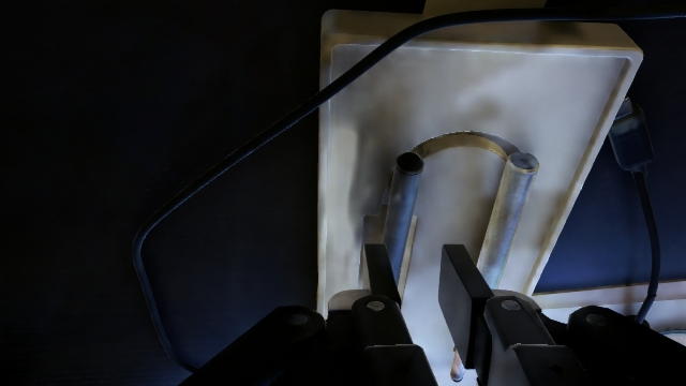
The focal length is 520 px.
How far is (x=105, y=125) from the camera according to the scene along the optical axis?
0.184 m

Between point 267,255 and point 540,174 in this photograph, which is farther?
point 267,255

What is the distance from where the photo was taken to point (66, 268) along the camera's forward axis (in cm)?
23.7

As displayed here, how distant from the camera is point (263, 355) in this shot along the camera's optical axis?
10.7 cm

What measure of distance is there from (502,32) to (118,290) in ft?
0.667

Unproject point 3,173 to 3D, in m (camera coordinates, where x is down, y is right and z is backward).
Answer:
(-0.008, -0.129, -0.198)

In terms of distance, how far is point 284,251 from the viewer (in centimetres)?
23.1

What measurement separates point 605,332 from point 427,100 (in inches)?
3.20

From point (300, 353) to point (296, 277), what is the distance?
0.432ft

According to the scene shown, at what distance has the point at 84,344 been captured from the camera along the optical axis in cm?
28.0

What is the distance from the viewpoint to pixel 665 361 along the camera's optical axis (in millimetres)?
108

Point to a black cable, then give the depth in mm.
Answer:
(362,64), 145 mm

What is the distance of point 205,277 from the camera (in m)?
0.243

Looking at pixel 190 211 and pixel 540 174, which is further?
pixel 190 211

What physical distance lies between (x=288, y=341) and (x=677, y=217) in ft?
0.622

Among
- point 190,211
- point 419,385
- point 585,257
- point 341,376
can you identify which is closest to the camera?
point 419,385

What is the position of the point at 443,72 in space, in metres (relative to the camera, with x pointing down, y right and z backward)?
(-0.036, 0.030, -0.155)

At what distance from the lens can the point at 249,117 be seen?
7.20 inches
